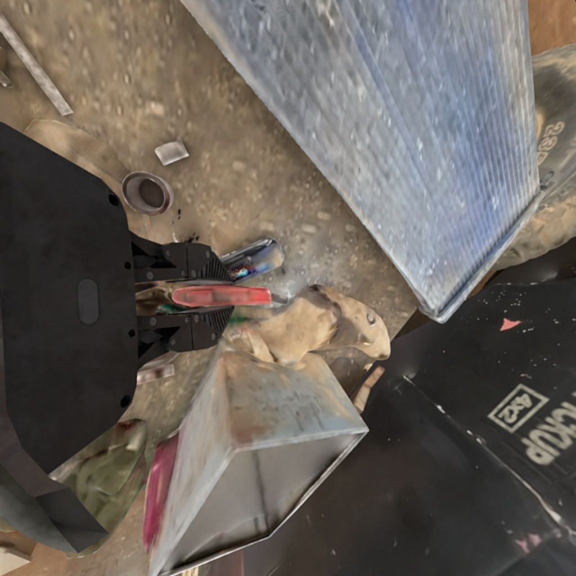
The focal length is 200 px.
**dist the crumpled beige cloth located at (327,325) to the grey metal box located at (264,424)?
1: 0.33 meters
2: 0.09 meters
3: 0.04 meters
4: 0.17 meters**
4: 0.17 meters

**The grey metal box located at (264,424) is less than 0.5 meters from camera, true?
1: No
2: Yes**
2: Yes

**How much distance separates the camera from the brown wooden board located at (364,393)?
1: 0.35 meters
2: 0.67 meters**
1: 0.35 meters

